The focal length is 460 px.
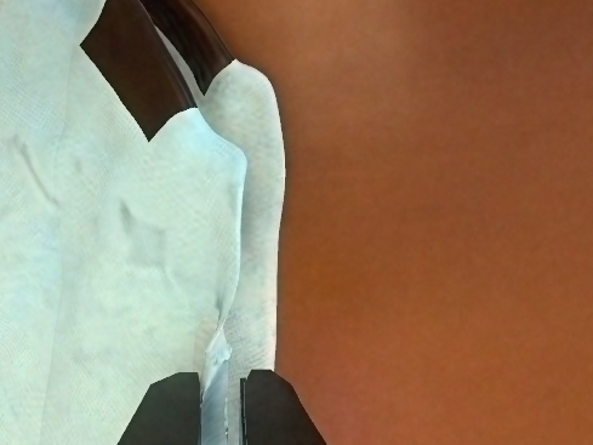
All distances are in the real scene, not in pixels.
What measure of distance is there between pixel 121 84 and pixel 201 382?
0.277 feet

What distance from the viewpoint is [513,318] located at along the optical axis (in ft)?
0.519

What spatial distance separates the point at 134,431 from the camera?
3.51 inches

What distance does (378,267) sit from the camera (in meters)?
0.156

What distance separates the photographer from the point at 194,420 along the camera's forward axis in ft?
0.309

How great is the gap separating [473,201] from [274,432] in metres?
0.095

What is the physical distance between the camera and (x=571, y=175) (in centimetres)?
15.2

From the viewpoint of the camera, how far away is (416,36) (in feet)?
0.478

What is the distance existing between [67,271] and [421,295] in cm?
11.5

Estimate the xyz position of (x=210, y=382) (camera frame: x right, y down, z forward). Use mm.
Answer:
(-21, 36, 108)

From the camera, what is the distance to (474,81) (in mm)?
148

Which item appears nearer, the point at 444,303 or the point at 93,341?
the point at 93,341

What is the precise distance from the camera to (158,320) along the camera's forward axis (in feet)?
0.411

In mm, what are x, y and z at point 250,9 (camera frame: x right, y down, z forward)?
(-16, -70, 144)

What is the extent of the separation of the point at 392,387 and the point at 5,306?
132 mm

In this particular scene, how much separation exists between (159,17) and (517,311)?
0.145m

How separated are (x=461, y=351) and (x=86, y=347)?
0.116 m

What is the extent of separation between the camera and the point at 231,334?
0.509 feet

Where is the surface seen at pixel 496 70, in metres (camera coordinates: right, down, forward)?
(0.057, -0.046, 0.147)
